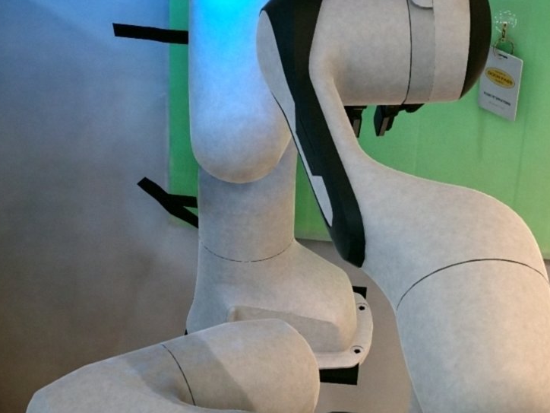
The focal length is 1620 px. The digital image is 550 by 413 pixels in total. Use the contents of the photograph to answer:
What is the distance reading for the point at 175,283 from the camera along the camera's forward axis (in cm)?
215.9

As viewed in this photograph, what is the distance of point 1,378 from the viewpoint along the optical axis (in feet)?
7.530

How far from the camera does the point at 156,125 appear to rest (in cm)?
201.3

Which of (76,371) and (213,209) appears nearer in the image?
(76,371)

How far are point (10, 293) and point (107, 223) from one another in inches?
7.55

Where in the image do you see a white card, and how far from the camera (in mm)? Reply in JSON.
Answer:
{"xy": [499, 71], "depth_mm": 1891}

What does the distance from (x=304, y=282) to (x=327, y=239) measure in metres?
0.217

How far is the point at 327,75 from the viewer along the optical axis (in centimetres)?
122.0

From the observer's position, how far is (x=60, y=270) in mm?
2167

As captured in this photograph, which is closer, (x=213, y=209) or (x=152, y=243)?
(x=213, y=209)

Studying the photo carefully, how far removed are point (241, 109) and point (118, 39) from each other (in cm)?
34.9

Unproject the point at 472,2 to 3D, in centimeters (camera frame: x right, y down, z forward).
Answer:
(15.4, -15.9, 126.1)

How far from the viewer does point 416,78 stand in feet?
4.102

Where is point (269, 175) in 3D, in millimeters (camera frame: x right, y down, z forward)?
(-6, -35, 1802)

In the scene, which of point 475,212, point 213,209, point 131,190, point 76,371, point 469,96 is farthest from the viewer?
point 131,190

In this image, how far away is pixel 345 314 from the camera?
1891 mm

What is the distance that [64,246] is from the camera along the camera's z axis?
2142 mm

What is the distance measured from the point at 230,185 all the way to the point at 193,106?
14.0 cm
